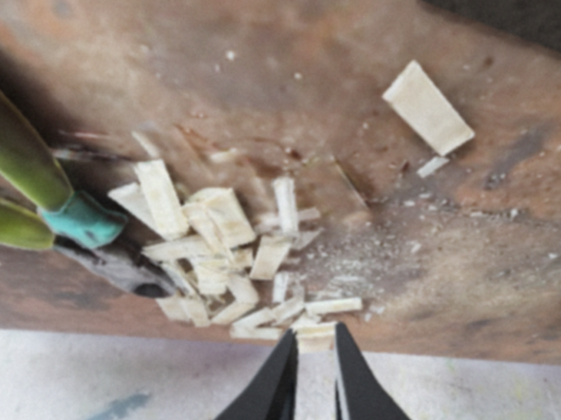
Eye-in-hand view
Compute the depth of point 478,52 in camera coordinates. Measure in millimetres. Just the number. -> 88
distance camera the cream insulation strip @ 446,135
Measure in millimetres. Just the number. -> 104
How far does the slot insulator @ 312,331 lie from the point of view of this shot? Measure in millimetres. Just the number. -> 99
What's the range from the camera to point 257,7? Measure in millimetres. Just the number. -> 91
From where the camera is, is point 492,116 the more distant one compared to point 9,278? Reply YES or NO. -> NO.
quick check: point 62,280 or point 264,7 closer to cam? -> point 264,7
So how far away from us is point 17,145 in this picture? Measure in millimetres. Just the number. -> 120
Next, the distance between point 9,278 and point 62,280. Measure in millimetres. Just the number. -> 32
